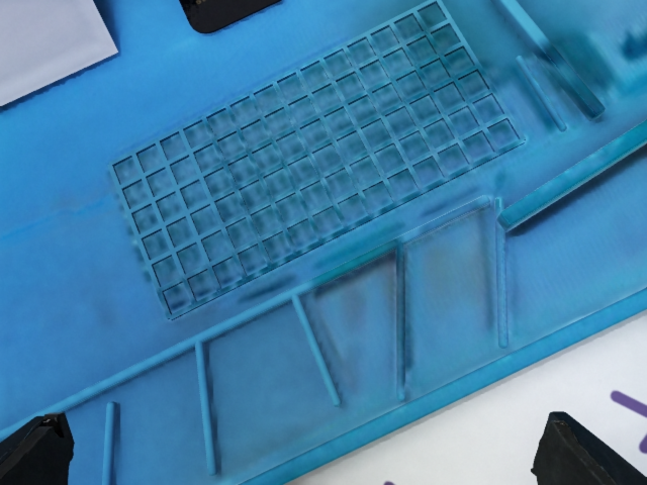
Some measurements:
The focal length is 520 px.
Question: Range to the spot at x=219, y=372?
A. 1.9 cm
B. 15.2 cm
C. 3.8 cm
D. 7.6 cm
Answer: B

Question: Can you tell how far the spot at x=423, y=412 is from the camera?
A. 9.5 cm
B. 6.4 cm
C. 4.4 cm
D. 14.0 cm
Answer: D

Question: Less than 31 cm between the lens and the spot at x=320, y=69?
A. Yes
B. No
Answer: A

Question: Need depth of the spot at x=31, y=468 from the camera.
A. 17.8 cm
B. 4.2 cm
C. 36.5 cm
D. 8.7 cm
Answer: D

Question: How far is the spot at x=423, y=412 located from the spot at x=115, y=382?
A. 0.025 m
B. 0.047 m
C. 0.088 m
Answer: C

